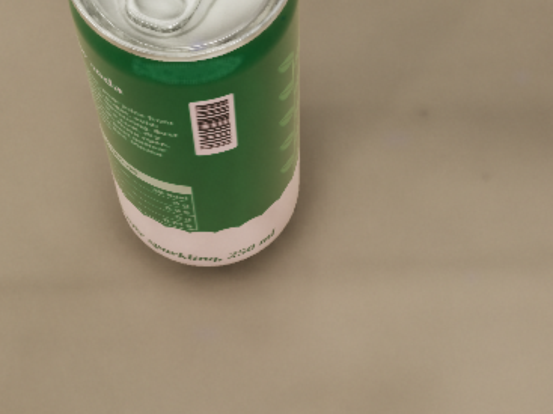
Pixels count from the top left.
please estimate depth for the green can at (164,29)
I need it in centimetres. 36.3 centimetres
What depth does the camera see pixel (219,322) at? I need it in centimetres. 47.4 centimetres
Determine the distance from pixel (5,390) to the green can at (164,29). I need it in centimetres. 14.6 centimetres
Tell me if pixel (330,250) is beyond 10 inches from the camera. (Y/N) Y
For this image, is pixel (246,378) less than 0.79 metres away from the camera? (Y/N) Y
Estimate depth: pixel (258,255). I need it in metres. 0.481 metres
